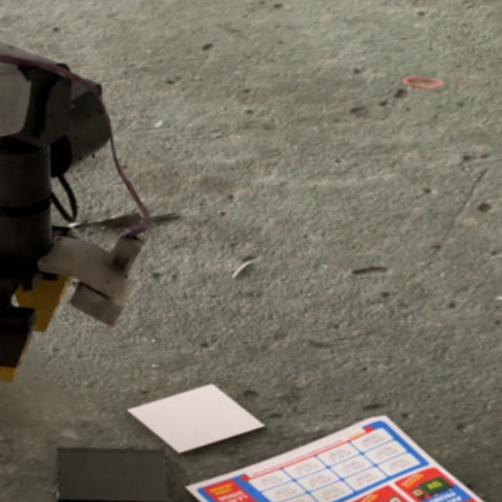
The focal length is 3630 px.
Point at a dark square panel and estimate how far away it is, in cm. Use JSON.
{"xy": [141, 479], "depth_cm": 305.8}
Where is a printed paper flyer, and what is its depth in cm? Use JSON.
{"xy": [361, 496], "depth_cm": 305.8}
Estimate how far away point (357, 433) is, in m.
3.128
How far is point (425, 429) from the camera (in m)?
3.174
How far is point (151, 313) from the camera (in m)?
3.317
